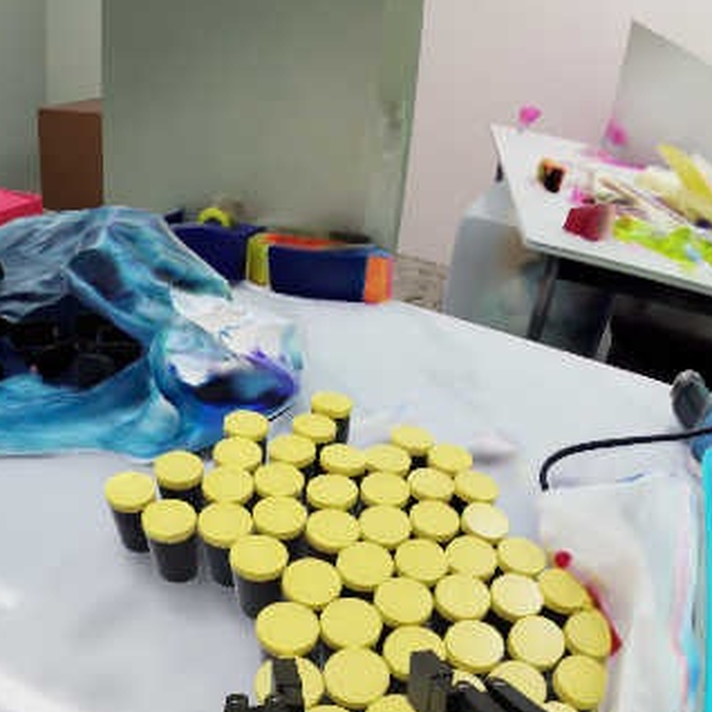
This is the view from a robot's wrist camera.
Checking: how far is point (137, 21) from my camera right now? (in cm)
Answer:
71.2 centimeters
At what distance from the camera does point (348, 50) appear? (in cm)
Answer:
70.5 centimeters
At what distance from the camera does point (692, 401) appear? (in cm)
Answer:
58.1 centimeters
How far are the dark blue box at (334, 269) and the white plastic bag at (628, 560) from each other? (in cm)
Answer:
50.6 centimeters
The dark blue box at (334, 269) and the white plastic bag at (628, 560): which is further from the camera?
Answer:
the dark blue box
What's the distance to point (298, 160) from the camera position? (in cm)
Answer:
77.9 centimeters
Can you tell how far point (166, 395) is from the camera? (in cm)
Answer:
46.4 centimeters
